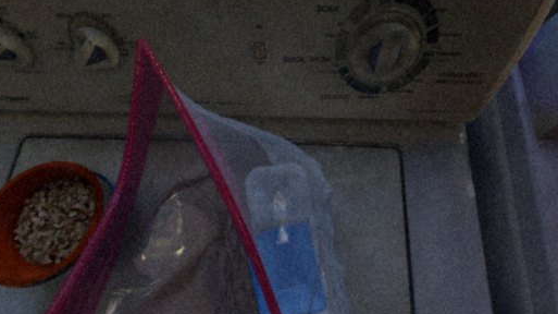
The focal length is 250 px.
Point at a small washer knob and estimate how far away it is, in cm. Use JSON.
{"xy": [96, 46], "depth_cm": 23.6}
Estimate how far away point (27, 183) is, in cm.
24.9
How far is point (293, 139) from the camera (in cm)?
32.5
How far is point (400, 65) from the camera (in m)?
0.241
